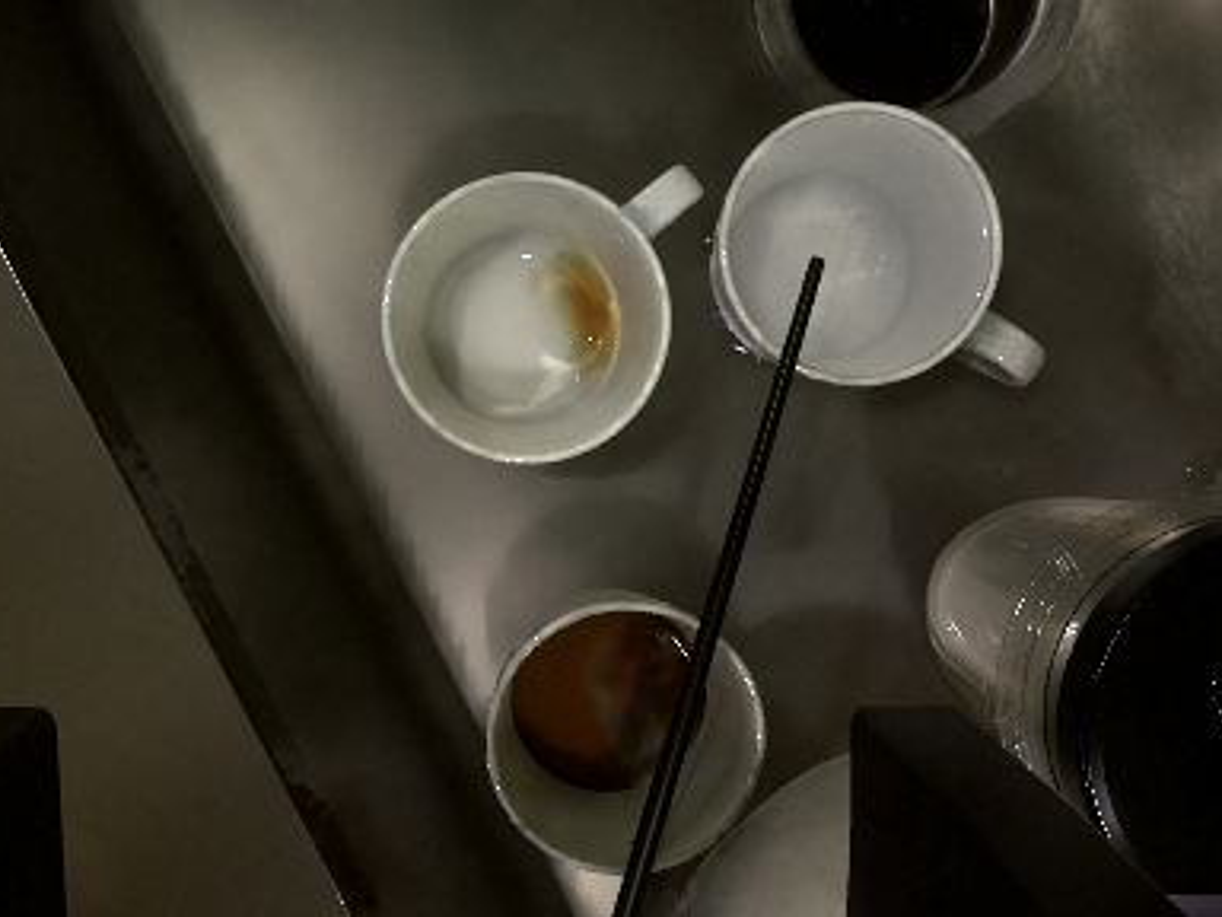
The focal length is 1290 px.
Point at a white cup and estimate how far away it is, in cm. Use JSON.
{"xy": [517, 319], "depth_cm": 46.5}
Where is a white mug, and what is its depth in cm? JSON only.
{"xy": [940, 259], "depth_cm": 40.6}
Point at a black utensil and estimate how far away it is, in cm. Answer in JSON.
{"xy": [704, 632], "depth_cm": 40.1}
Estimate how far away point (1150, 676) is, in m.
0.274
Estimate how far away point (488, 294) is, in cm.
46.4
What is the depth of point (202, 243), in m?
0.461
